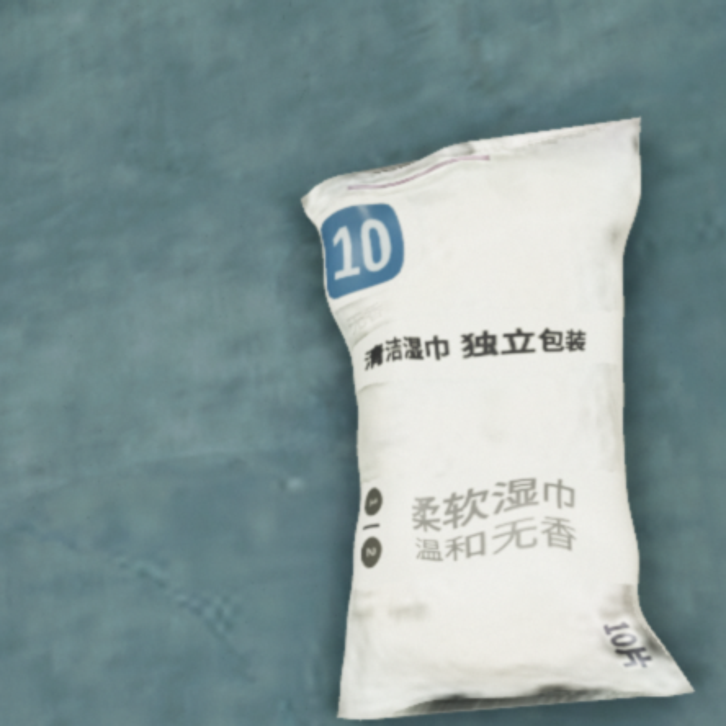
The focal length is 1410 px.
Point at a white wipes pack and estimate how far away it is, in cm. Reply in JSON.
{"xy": [476, 349], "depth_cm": 46.8}
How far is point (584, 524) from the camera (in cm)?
45.1
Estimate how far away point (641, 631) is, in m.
0.445
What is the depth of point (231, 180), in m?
0.537
